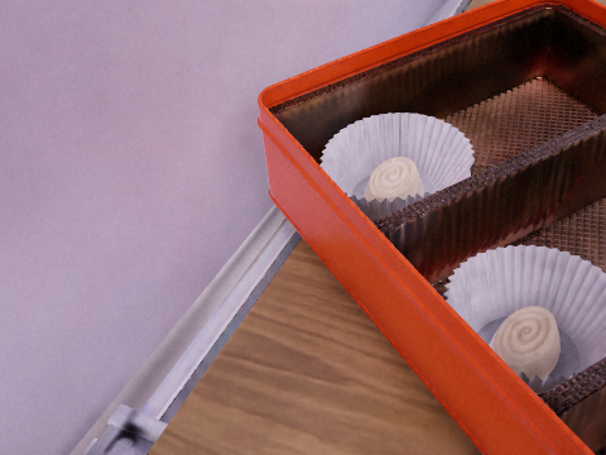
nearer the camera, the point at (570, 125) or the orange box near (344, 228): The orange box near (344, 228).
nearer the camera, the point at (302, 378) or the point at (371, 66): The point at (302, 378).
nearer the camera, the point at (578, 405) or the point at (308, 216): The point at (578, 405).
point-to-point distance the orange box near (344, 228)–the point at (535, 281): 87 millimeters.
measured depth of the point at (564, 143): 346 millimeters.
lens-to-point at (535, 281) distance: 328 millimeters.
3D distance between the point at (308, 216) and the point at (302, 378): 81 millimeters.
